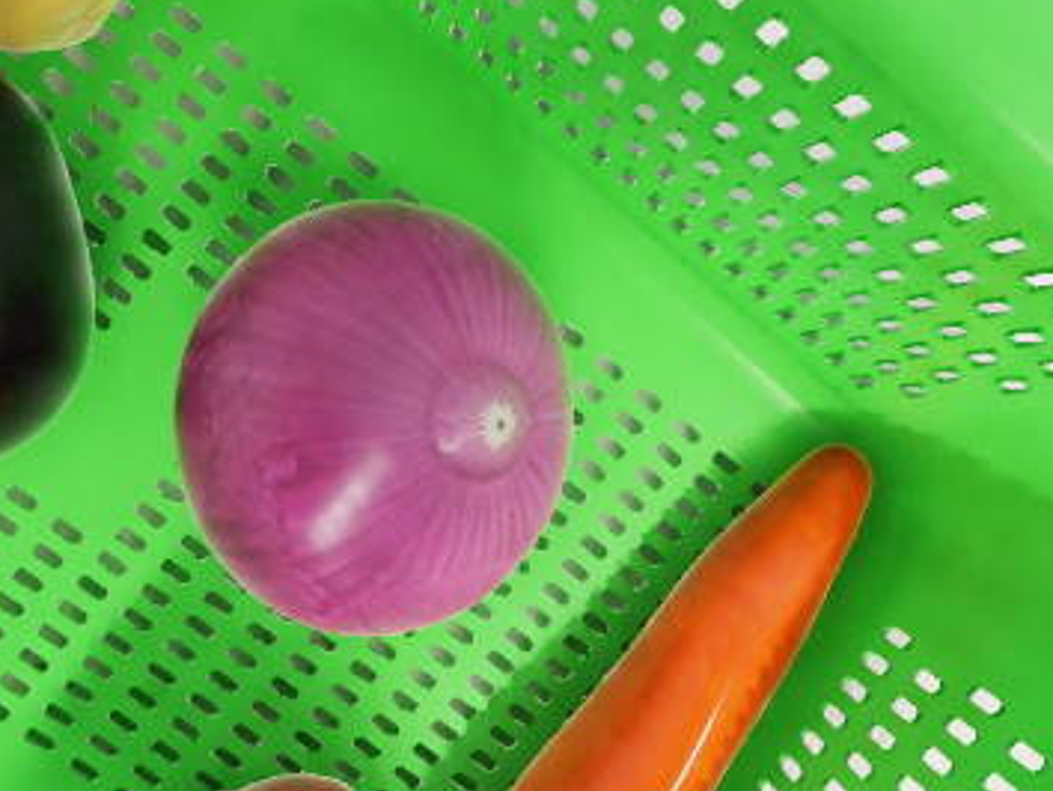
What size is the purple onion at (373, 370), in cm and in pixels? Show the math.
True size ≈ 7.2 cm
Opposite edges: (373, 199), (373, 636)
Apparent size = 636 - 199 = 437 px
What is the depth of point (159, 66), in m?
0.181
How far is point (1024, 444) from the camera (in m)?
0.155
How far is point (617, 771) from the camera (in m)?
0.171
